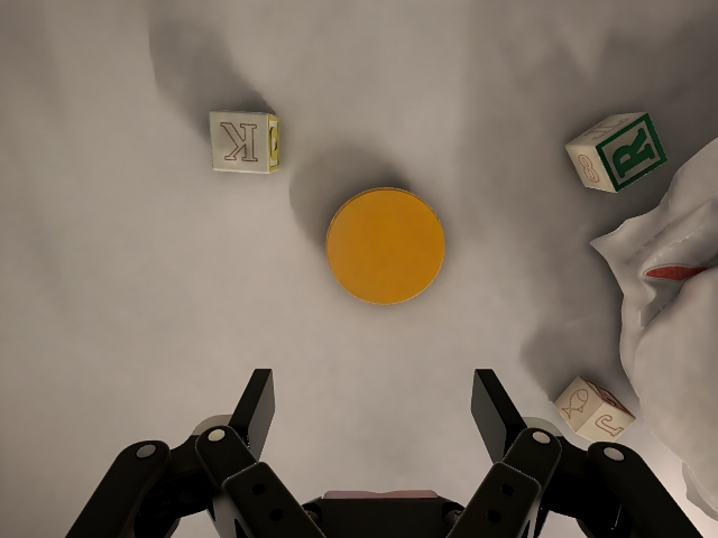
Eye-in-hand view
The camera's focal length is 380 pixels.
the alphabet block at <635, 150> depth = 19.9 centimeters
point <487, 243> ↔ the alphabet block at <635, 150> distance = 9.0 centimeters
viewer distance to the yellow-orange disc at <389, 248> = 22.6 centimeters
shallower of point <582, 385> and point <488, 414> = Point <488, 414>
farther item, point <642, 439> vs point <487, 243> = Point <642, 439>
